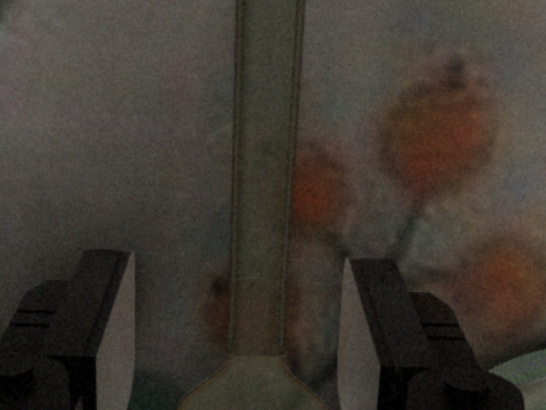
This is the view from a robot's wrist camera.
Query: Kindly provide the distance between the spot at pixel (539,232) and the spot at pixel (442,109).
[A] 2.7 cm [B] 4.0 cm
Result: [A] 2.7 cm
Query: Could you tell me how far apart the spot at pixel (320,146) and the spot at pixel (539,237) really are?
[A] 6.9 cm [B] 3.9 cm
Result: [B] 3.9 cm
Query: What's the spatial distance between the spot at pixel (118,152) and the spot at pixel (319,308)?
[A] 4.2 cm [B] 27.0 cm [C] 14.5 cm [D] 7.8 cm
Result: [A] 4.2 cm
